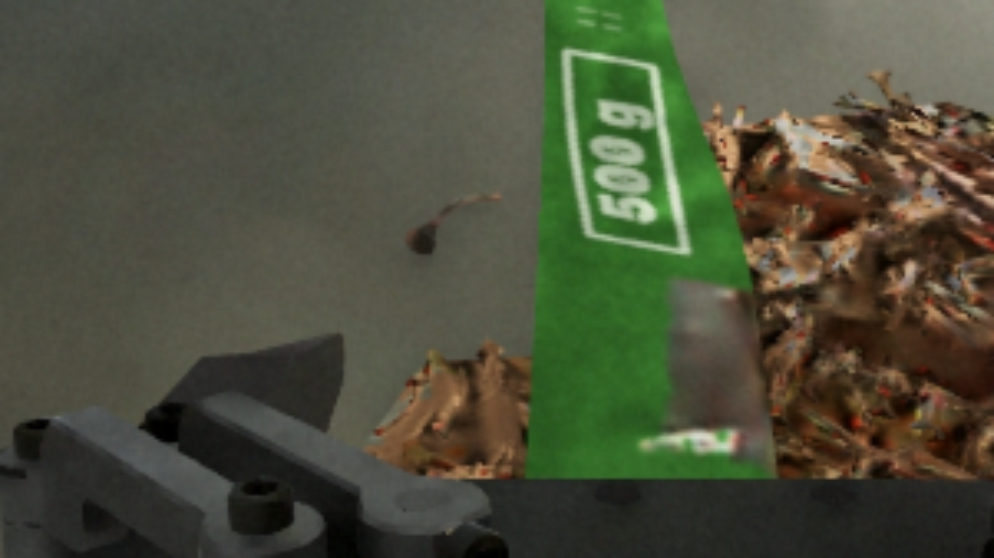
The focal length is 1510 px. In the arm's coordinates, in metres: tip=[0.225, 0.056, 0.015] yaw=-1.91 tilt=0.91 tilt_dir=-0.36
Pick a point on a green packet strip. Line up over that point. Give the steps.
Green packet strip: at (665, 321)
Where the gripper would land: (664, 528)
Gap right in the picture ~ 0.001 m
Gap up in the picture ~ 0.044 m
Picture right, in the arm's axes = (cos(yaw), sin(yaw)) = (cos(-1.91), sin(-1.91)) = (-0.333, -0.943)
Picture up, in the arm's axes = (-sin(yaw), cos(yaw)) = (0.943, -0.333)
Move = gap right * picture right + gap up * picture up = 0.001 * (-0.333, -0.943) + 0.044 * (0.943, -0.333) = (0.041, -0.016) m
Target = tip + move = (0.225, 0.056) + (0.041, -0.016) = (0.266, 0.040) m
Distance to move = sqrt(0.041**2 + (-0.016)**2) = 0.044 m
Lined up before the move (within 0.02 m)? 0.044 >= 0.02, so no
